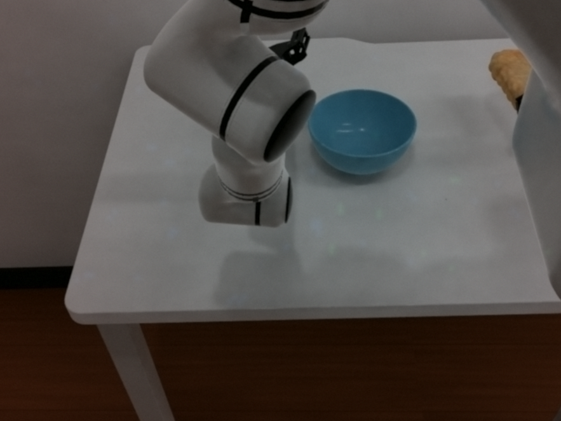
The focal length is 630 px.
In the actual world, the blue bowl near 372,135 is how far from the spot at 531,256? 29 cm
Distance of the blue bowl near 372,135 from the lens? 94 cm
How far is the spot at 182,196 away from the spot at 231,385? 75 cm
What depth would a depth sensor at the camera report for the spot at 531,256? 78 cm
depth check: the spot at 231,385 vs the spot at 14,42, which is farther The spot at 231,385
